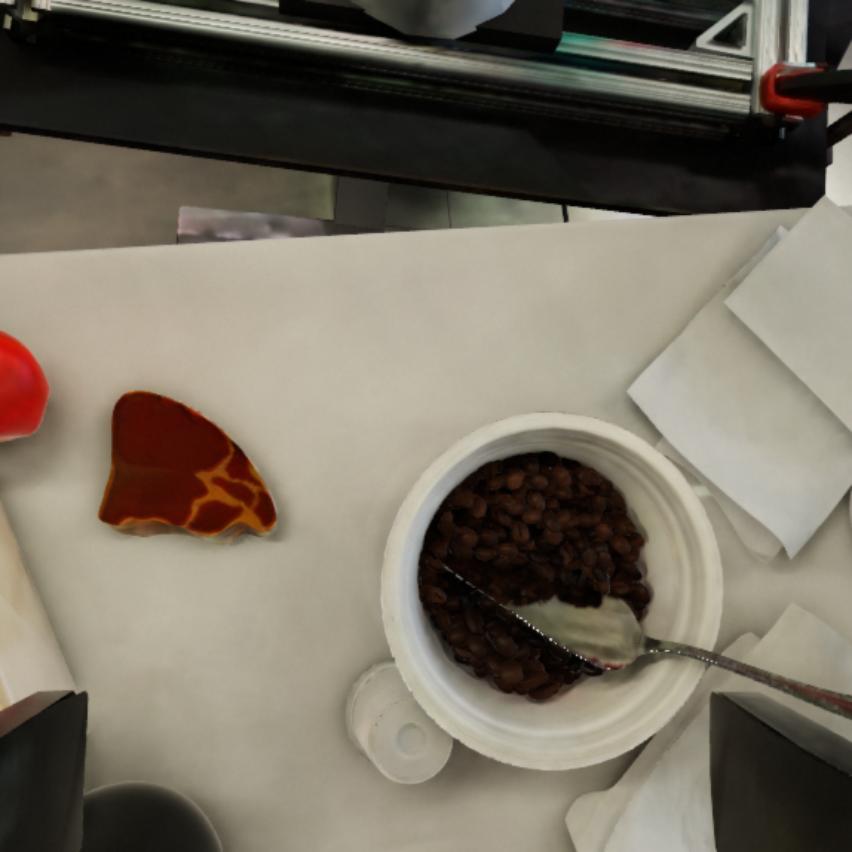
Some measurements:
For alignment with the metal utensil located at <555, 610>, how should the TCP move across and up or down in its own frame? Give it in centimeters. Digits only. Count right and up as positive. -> 7.4, -1.6
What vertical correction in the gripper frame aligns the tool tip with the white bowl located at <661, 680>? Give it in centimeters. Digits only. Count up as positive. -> -4.6
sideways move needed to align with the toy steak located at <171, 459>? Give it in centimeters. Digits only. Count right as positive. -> -10.7
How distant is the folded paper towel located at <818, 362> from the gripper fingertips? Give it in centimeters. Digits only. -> 35.8
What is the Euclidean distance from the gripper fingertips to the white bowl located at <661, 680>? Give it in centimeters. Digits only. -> 26.1
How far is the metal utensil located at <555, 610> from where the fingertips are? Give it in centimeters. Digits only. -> 24.6
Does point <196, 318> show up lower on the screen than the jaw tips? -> no
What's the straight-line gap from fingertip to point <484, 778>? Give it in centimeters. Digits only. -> 29.2
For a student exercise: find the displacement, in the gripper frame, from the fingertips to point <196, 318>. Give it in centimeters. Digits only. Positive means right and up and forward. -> -10.0, 12.6, 24.5
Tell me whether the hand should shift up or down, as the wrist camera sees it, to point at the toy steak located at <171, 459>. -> up
